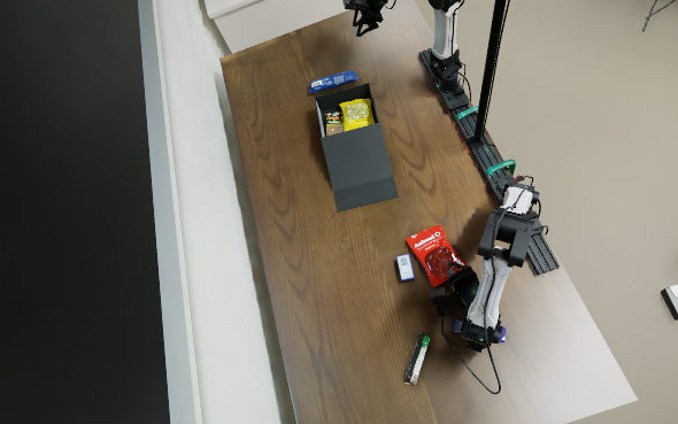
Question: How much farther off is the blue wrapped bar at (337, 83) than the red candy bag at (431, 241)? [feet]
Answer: 1 foot.

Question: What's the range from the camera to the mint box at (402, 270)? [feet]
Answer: 4 feet.

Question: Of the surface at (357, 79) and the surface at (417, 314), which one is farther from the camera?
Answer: The surface at (357, 79).

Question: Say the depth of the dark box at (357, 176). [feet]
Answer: 5 feet.

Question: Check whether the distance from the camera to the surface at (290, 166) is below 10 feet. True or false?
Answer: True.

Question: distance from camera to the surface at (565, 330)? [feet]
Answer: 4 feet.

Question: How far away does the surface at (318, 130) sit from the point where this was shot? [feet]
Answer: 5 feet.

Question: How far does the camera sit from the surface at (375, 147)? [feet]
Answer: 5 feet.

